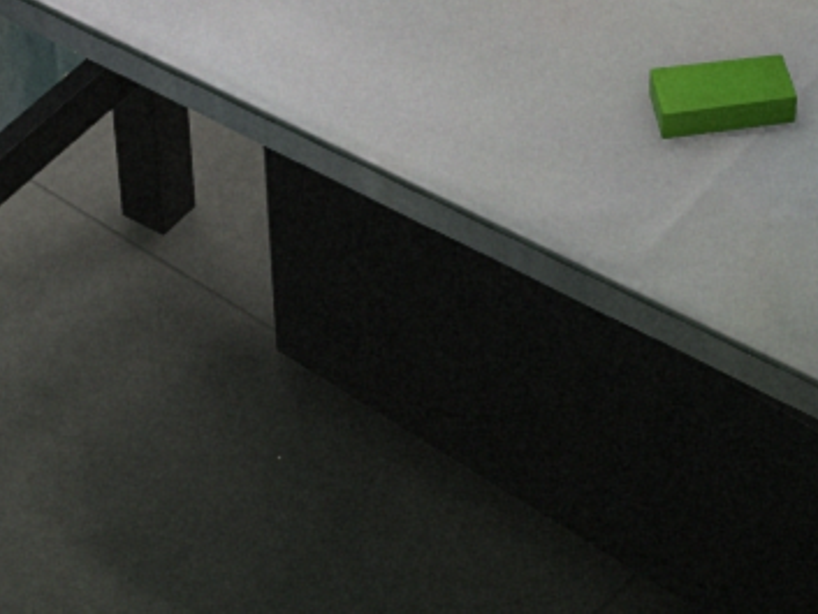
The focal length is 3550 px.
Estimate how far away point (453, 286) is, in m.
2.231
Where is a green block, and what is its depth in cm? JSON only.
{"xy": [740, 84], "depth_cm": 152.4}
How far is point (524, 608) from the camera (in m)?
2.282
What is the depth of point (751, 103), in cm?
151.4
